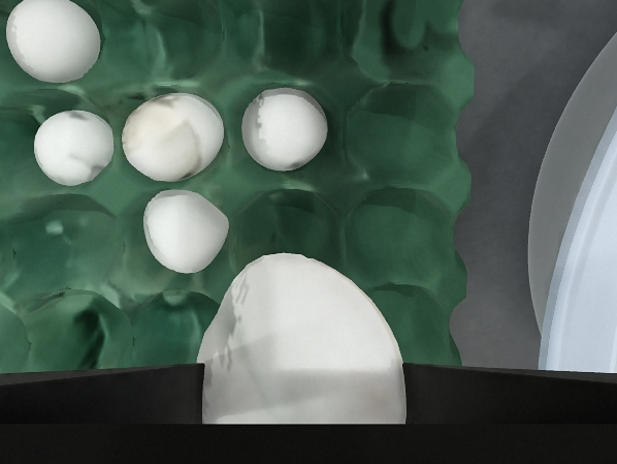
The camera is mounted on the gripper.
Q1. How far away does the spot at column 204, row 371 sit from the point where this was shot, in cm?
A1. 10.6 centimetres

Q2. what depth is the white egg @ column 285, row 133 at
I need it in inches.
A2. 9.7 inches

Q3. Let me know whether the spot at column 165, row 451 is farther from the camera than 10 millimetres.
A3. Yes

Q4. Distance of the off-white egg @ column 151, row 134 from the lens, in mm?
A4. 239 millimetres

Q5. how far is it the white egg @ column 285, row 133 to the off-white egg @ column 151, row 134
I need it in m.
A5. 0.060 metres

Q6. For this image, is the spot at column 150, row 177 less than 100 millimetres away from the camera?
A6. No

